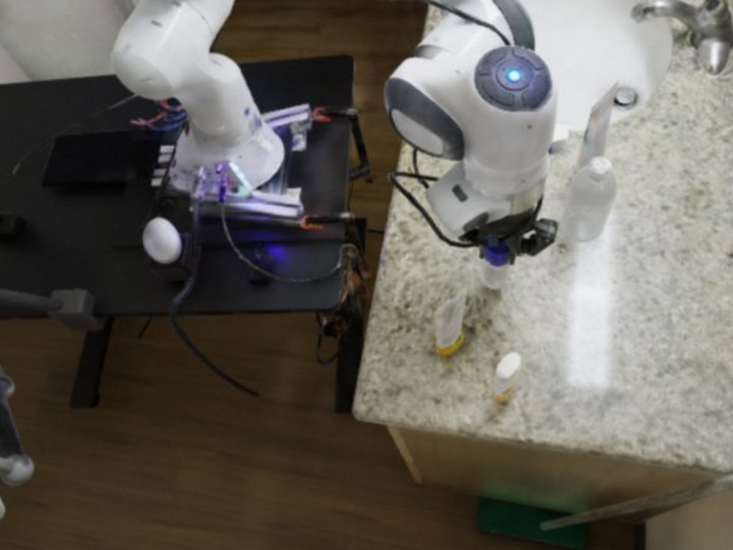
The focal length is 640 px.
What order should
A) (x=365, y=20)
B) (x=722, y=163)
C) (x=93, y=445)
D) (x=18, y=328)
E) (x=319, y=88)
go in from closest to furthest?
(x=722, y=163), (x=319, y=88), (x=93, y=445), (x=18, y=328), (x=365, y=20)

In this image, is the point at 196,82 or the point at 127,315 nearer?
the point at 196,82

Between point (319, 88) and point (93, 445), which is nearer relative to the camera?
point (319, 88)

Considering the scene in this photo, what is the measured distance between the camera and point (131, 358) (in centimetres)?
197.3

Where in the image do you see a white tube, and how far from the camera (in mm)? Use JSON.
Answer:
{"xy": [452, 317], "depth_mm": 858}

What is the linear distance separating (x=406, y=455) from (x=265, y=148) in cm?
66.2

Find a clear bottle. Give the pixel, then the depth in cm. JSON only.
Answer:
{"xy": [590, 219], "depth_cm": 92.5}

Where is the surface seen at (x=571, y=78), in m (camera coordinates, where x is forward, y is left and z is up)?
(1.319, -0.421, 0.403)

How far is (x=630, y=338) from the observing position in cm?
91.6

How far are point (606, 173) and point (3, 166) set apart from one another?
125.4 cm

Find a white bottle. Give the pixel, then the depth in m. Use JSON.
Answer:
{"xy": [508, 371], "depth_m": 0.802}

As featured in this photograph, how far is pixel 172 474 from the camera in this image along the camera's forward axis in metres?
1.795

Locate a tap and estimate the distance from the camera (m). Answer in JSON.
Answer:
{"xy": [714, 39], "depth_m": 1.086}

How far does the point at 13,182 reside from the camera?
4.520 ft

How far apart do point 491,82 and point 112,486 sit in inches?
66.10

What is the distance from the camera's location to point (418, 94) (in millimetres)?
624

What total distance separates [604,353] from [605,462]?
0.664 feet

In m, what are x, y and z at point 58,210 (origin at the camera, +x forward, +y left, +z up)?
(1.325, 0.643, 0.135)

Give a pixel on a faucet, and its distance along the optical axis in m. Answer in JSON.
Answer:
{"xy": [709, 6], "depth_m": 1.052}

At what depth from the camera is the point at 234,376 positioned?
1.897 m

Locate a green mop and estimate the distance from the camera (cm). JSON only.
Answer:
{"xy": [534, 519], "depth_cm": 158.1}

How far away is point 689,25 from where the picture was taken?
1087mm

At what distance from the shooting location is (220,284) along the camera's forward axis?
1188mm
